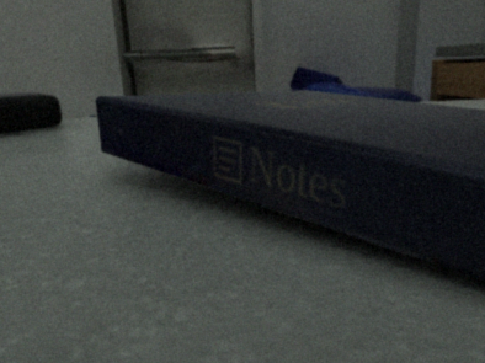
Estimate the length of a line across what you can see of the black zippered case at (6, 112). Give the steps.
True size ~ 5.1 cm
Opposite edges: (5, 93), (8, 132)
Size in pixels = sqrt((8 - 5)**2 + (132 - 93)**2) = 39 px
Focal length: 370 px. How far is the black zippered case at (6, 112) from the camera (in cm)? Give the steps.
Distance from the camera = focal length * true size / size in pixels = 370 * 5.1 / 39 = 48.4 cm
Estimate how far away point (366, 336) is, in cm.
10.5
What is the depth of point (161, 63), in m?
1.996
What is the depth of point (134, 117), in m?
0.217
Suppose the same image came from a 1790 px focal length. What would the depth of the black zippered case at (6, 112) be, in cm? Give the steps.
Distance from the camera = focal length * true size / size in pixels = 1790 * 5.1 / 39 = 234.1 cm
